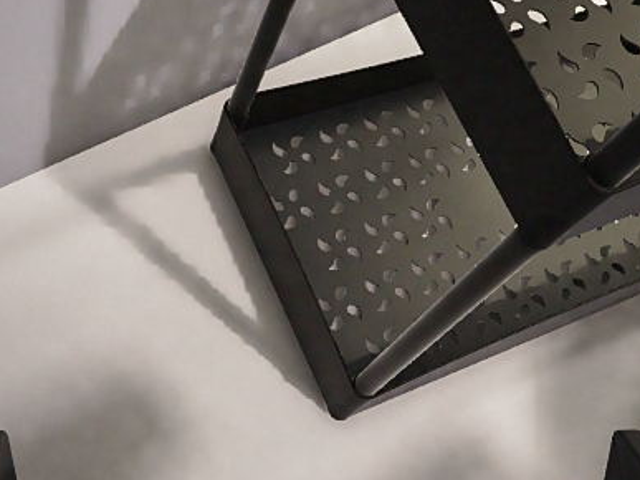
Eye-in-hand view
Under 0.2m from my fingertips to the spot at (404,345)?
nope

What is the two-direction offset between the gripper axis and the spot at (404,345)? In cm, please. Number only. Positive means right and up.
4.2, -22.2

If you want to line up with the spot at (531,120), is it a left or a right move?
right

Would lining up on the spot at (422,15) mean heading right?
yep

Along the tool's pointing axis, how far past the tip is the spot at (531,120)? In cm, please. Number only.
23.2

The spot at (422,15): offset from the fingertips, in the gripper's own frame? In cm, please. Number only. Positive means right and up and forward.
4.1, -5.8, 29.0

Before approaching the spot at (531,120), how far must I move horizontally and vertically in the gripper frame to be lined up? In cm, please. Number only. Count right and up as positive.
7.4, -7.4

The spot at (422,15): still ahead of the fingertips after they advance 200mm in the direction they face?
yep

